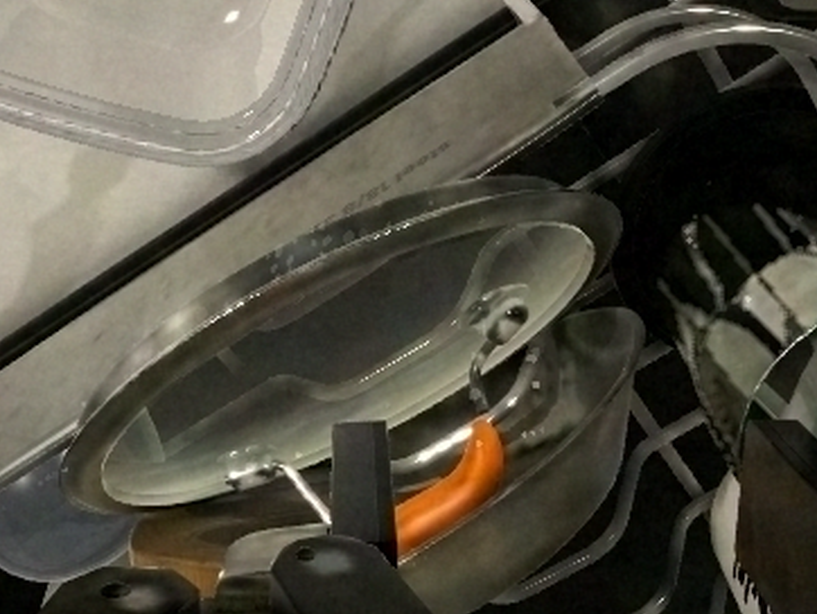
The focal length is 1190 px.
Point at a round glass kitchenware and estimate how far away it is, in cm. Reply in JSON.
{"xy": [506, 267], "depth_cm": 26.3}
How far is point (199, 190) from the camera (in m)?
0.40
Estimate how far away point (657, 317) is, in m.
0.35
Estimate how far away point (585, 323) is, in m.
0.35
